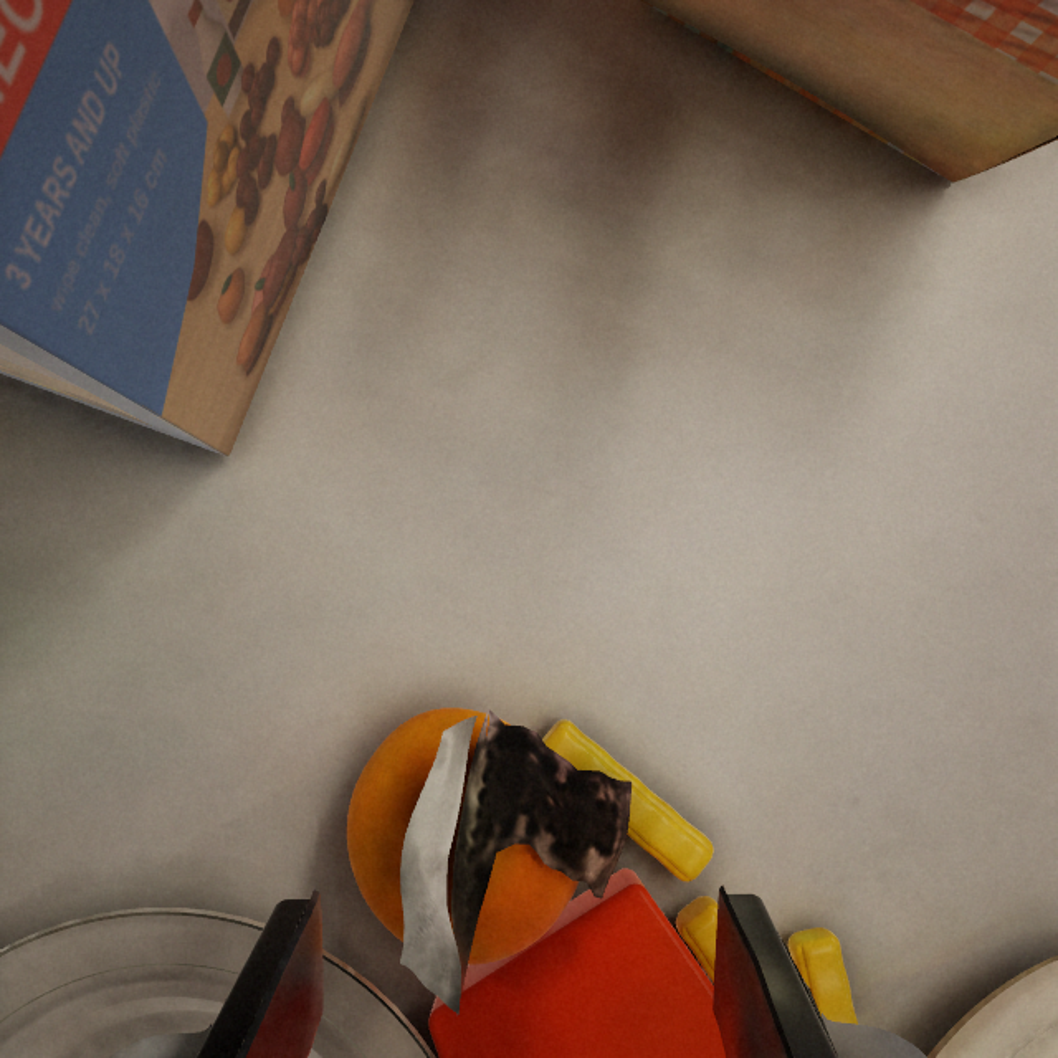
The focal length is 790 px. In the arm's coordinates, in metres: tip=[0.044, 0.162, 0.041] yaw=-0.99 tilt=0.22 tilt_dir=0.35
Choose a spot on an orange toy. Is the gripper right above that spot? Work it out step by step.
Orange toy: pixel (460, 781)
Going straight down, the gripper lands at: (512, 861)
Gap right in the image ~ -0.011 m
Gap up in the image ~ 0.020 m
Image right, in the arm's axes = (cos(yaw), sin(yaw)) = (cos(-0.99), sin(-0.99)) = (0.549, -0.836)
Image up, in the arm's axes = (-sin(yaw), cos(yaw)) = (0.836, 0.549)
Move = gap right * image right + gap up * image up = -0.011 * (0.549, -0.836) + 0.020 * (0.836, 0.549) = (0.011, 0.020) m
New position = tip + move = (0.044, 0.162) + (0.011, 0.020) = (0.055, 0.182) m
Distance to move = sqrt(0.011**2 + 0.020**2) = 0.023 m
Lined up (within 0.02 m)? 0.023 >= 0.02, so no
